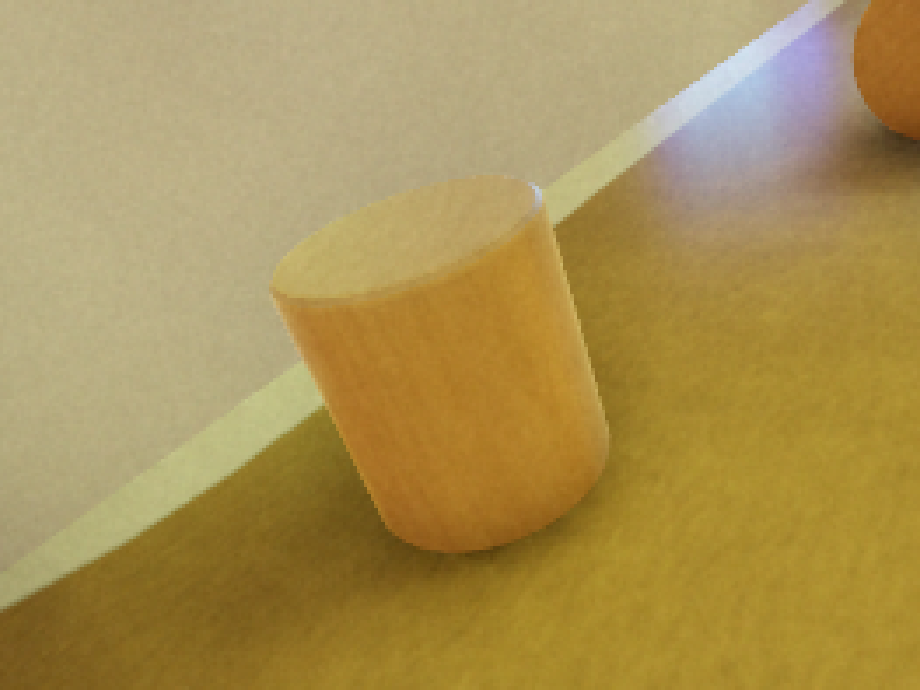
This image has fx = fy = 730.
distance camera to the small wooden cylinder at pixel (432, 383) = 65 mm
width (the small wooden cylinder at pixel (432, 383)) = 26 mm
